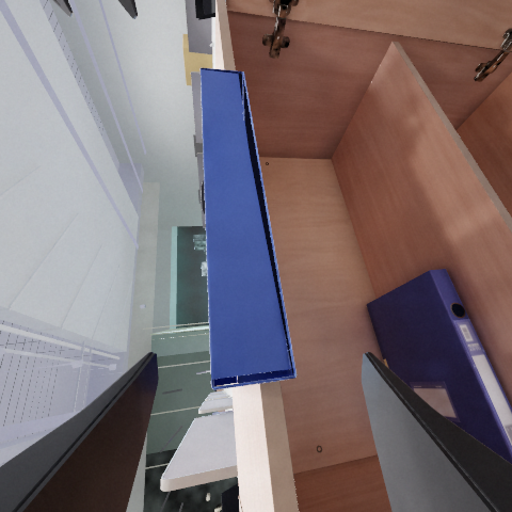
the blue folder at (x=229, y=175) L-R distance from jaws	Left by 0.019 m.
end-effector offset to the spot at pixel (x=262, y=261)	Right by 0.001 m, up by 0.029 m, forward by 0.051 m.
in-plane offset from the tool axis to the spot at pixel (x=275, y=399)	Right by 0.012 m, down by 0.096 m.
fingertips to the spot at pixel (x=216, y=361)	0.028 m.
Aim at the blue folder at (x=229, y=175) image vertical direction	Up.
